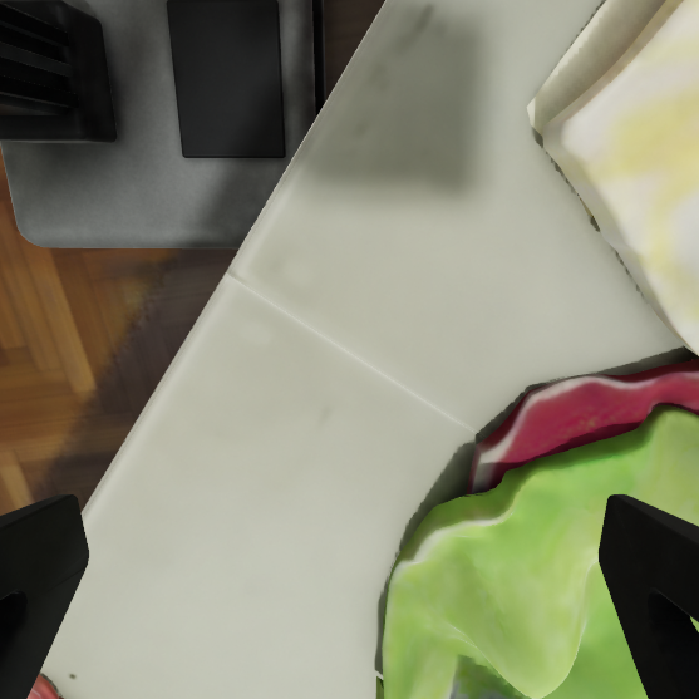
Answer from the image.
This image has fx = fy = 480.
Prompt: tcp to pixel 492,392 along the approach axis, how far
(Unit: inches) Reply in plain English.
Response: It's 6 in.

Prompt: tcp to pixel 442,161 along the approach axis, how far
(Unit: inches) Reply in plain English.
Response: It's 6 in.

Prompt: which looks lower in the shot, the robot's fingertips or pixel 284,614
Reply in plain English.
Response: Pixel 284,614 is lower in the shot.

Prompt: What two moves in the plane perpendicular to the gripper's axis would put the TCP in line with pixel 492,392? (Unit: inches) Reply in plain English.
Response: You'd move 3 in to the right and 2 in down.

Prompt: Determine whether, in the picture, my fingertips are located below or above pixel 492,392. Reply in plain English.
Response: In the picture, the fingertips are below pixel 492,392.

